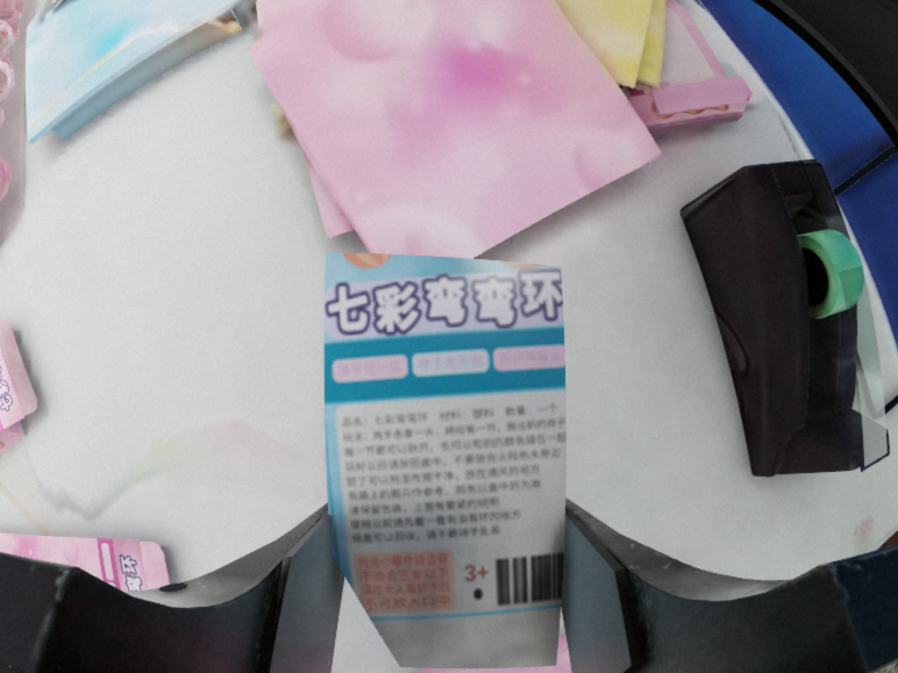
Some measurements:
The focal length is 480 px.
Input: is the gripper right of the black tape dispenser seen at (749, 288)
Yes or no?
Output: no
Input: Teleop check — nudging the hand 0.1m forward, would it still be short of the green tape roll? Yes or no?
Output: no
Input: How far is the pink sheet seen at (506, 91) from where the fingertips are?
Output: 0.188m
Input: Sideways move to line up with the green tape roll, please.
Output: right 0.163m
